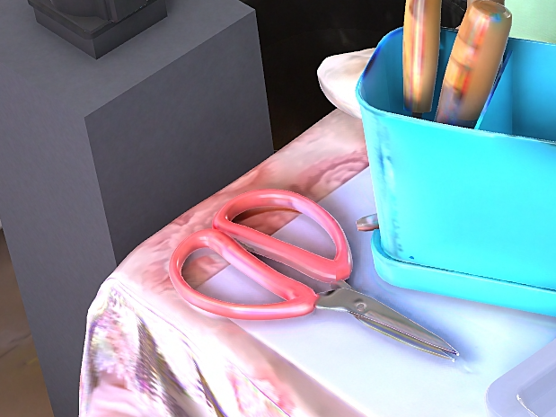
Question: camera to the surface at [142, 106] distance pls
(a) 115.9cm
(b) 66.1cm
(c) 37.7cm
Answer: (a) 115.9cm

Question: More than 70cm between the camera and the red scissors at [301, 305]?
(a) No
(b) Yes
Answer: (b) Yes

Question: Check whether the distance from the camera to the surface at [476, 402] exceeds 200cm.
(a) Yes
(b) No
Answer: (b) No

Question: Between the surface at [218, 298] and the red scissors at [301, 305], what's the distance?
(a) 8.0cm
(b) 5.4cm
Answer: (b) 5.4cm

